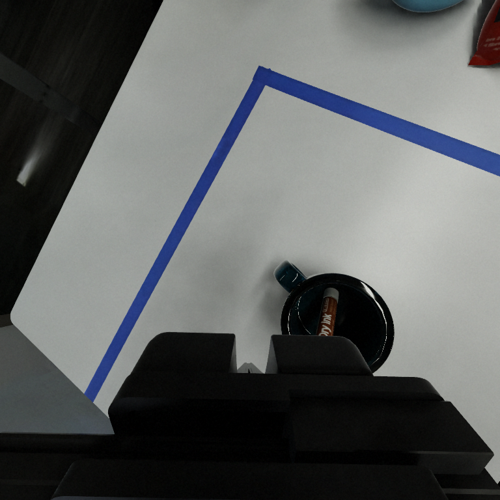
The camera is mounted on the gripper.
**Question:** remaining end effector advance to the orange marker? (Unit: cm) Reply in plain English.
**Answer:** That'd be 8.3 centimeters.

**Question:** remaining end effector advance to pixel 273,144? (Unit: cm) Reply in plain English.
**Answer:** That'd be 25.5 centimeters.

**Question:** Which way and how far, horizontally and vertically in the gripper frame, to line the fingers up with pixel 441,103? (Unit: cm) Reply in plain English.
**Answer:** Go 24.8 centimeters to the right and 20.4 centimeters up.

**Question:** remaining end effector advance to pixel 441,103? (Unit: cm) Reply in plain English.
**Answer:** That'd be 22.1 centimeters.

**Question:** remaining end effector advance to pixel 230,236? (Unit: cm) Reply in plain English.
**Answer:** That'd be 21.2 centimeters.

